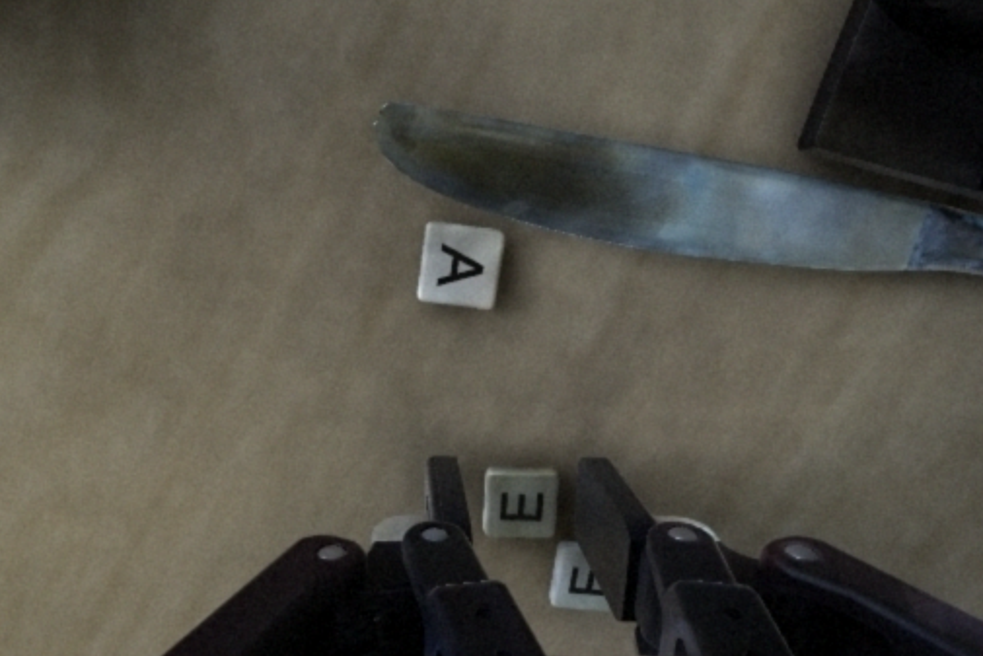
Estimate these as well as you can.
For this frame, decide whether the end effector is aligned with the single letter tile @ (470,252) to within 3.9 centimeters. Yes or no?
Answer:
No
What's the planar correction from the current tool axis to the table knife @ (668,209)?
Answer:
3.4 centimeters right, 6.8 centimeters up
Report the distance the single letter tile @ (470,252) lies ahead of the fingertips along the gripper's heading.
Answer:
0.8 centimeters
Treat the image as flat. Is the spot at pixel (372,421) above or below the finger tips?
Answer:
Above
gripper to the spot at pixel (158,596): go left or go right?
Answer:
Left
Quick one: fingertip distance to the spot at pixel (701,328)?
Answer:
6.2 centimeters
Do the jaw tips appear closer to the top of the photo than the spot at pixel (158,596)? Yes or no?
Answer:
Yes
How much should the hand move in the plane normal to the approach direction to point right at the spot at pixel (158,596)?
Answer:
9.7 centimeters left, 3.9 centimeters down
